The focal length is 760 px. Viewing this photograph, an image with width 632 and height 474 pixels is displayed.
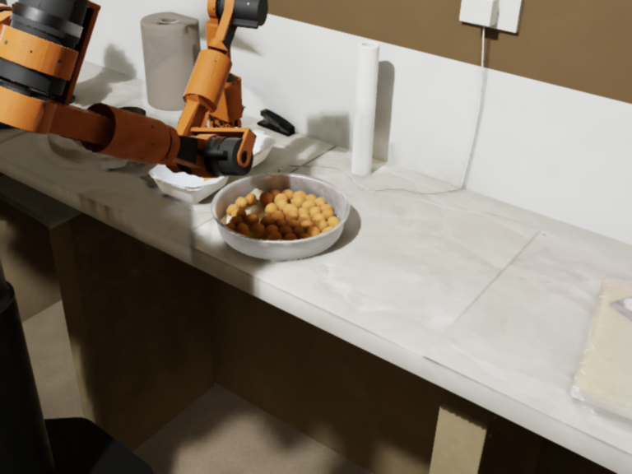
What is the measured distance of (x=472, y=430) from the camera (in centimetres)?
131.6

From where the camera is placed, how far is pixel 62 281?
77.89 inches

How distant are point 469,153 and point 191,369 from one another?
4.205ft

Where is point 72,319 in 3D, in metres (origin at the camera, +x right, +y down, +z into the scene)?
(-0.655, 0.222, 2.038)

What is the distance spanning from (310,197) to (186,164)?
424 mm

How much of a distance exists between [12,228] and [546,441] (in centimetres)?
191.2

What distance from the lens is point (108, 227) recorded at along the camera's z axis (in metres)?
1.947

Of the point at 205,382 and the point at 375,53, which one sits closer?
the point at 375,53

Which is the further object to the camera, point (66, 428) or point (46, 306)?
point (46, 306)

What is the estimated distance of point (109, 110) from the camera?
1003mm

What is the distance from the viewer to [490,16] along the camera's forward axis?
1.425 m

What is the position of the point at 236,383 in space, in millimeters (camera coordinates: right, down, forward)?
(-267, 494, 2555)

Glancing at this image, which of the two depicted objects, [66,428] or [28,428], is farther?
[66,428]

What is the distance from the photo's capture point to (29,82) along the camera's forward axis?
862 mm

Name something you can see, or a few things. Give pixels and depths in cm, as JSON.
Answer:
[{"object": "silver metal bowl", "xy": [290, 247], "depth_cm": 138.4}, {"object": "white foam takeaway box", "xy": [182, 190], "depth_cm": 155.2}, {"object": "white upright tube", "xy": [366, 94], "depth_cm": 159.7}, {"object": "black stapler", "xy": [276, 122], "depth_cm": 187.6}]

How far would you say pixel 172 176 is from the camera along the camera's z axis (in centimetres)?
162.8

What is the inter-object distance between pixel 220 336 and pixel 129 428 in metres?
0.405

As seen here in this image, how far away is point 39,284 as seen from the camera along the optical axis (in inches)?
113.28
